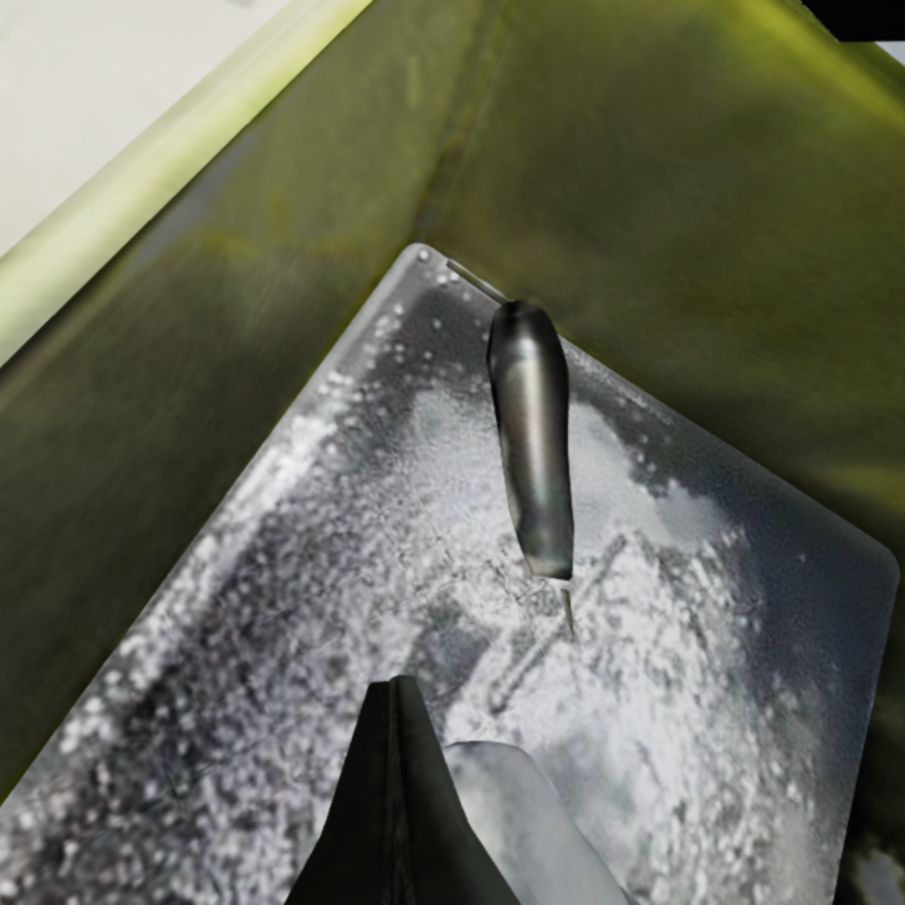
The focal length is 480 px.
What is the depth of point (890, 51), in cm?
42.6
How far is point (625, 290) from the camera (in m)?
0.209
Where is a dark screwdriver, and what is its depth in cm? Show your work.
Pixel: (516, 395)
Opposite edges: (517, 301), (559, 579)
Apparent span = √((559 - 517)² + (579 - 301)²) = 281 px
Physical span ≈ 13.1 cm
Distance = focal length × physical span / apparent span = 480 × 13.1 / 281 = 22.4 cm
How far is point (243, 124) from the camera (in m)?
0.073
